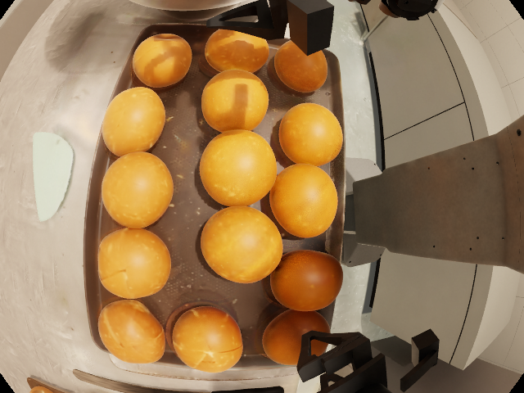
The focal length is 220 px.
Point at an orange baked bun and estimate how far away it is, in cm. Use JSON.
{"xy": [229, 241], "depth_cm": 23.4}
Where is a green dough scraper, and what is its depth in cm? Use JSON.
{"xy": [47, 174], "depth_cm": 23.8}
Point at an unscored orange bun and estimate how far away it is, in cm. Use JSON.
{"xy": [315, 284], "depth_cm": 24.7}
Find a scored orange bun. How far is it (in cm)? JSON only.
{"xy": [125, 273], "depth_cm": 20.1}
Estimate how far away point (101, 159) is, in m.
0.257
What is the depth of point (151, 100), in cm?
23.8
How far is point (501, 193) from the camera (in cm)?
16.3
